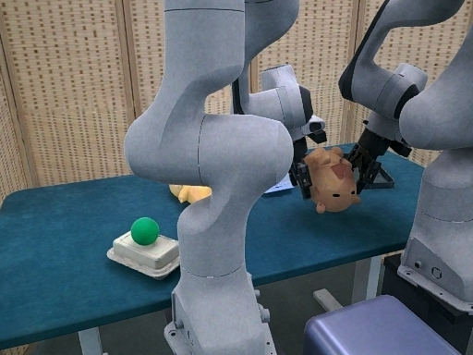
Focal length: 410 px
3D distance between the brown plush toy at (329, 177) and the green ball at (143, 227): 45.9cm.
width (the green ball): 6.1cm.
